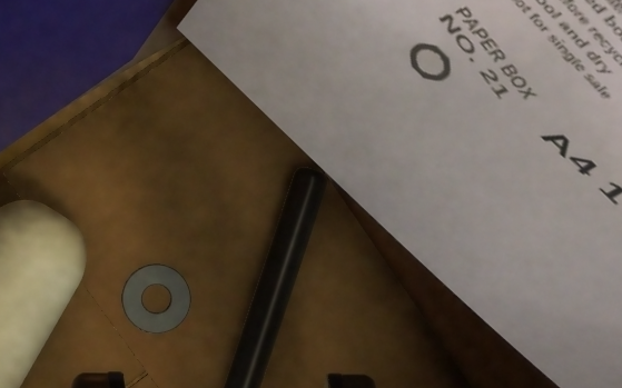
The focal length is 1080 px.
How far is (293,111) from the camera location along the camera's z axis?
0.13m

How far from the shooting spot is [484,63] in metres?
0.11

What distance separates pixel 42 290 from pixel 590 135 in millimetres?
187

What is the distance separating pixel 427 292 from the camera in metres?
0.30

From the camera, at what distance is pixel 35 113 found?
0.14 m

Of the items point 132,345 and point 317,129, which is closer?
point 317,129

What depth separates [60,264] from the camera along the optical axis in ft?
0.89

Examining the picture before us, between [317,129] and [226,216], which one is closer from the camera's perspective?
[317,129]

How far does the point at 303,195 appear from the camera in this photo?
0.30m

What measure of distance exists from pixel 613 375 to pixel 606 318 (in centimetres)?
1.2

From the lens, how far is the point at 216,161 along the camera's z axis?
30.8cm

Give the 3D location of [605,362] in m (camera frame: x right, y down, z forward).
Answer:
(0.037, 0.021, 0.140)

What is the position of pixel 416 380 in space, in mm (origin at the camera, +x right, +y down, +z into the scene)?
(31, 54, 321)

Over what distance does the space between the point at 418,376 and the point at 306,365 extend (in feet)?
0.11

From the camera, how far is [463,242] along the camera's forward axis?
13.6 centimetres

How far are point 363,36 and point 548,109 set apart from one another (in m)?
0.02

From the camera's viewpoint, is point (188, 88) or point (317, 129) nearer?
point (317, 129)
